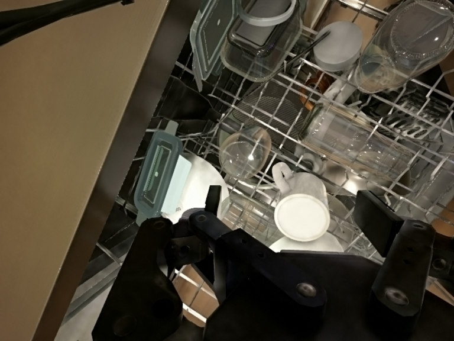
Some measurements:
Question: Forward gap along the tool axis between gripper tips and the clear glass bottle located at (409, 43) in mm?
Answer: around 135 millimetres

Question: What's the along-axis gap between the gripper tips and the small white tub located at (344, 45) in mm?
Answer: around 283 millimetres

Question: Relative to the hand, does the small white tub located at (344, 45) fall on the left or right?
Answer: right

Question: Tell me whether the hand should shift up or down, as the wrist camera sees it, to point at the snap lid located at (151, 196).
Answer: down

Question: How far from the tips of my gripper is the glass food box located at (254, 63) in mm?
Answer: around 279 millimetres

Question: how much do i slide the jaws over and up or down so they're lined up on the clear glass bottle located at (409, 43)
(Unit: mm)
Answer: 144 millimetres to the right, 107 millimetres up

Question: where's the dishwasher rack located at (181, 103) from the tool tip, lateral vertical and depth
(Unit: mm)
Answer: 136 millimetres to the left, 29 millimetres up, 300 millimetres forward

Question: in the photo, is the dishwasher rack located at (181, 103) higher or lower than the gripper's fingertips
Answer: higher

